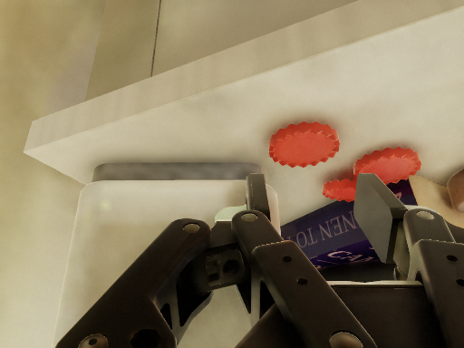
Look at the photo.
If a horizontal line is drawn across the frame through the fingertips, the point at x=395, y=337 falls below it.
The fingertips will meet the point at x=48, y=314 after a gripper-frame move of 14 centimeters left, 9 centimeters down and 2 centimeters forward.
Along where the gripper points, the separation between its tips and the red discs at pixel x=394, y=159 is 2 centimeters.
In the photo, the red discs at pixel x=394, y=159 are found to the right of the gripper.
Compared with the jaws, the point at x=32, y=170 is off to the left.
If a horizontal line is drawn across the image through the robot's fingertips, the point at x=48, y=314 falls below it.
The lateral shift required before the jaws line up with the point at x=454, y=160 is 8 centimeters right.
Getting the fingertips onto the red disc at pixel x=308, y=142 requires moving 0 centimeters right, 2 centimeters up and 1 centimeter forward.
